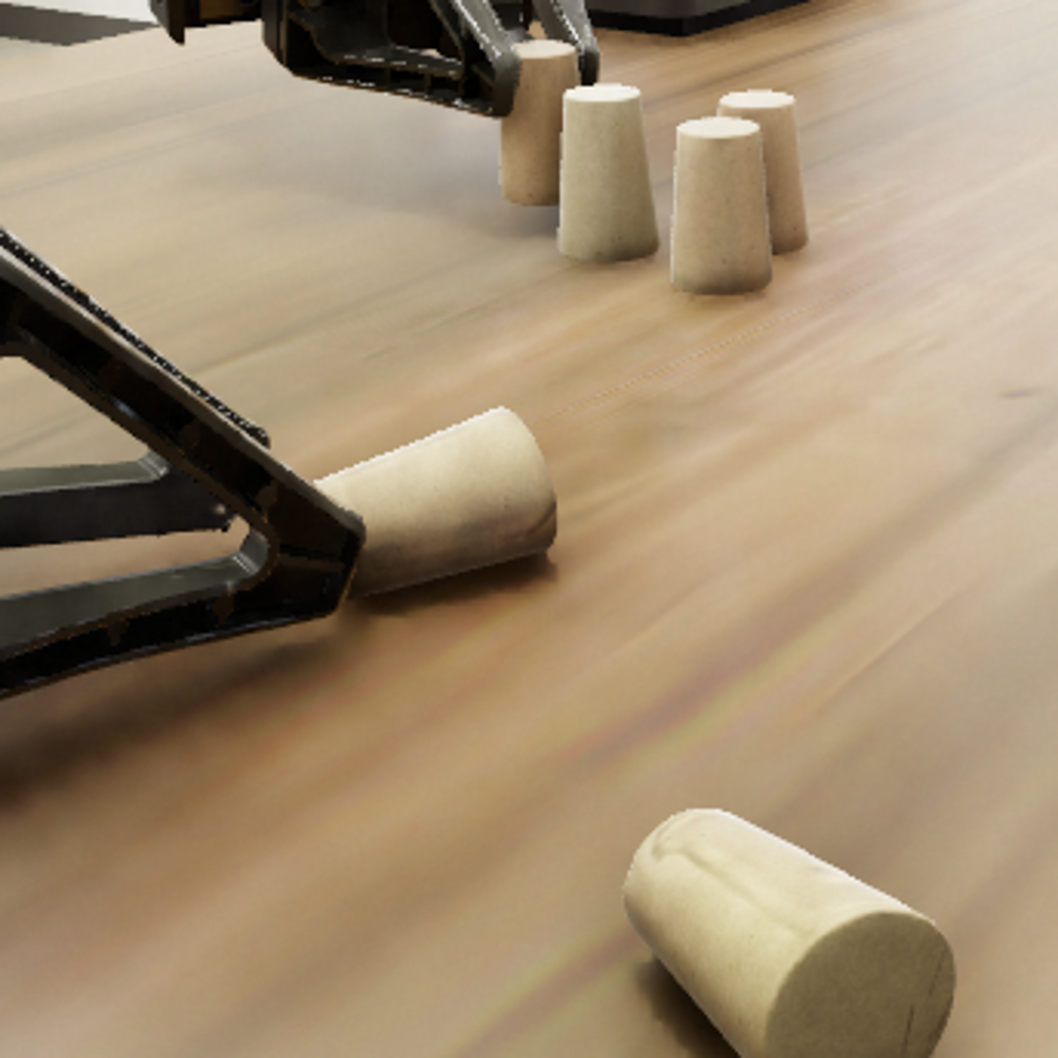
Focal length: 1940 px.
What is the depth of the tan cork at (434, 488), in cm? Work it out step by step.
True size ≈ 1.9 cm
Edges: (421, 440), (457, 571)
Size in pixels = √((457 − 421)² + (571 − 440)²) = 136 px
Distance from the camera = focal length × true size ÷ size in pixels = 1940 × 1.9 ÷ 136 = 27.1 cm
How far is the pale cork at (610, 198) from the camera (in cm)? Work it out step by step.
True size ≈ 3.5 cm
Edges: (610, 86), (610, 261)
Size in pixels = 261 − 86 = 175 px
Distance from the camera = focal length × true size ÷ size in pixels = 1940 × 3.5 ÷ 175 = 38.8 cm
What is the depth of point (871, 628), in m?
0.259
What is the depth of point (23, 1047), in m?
0.185
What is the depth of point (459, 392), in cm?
33.9
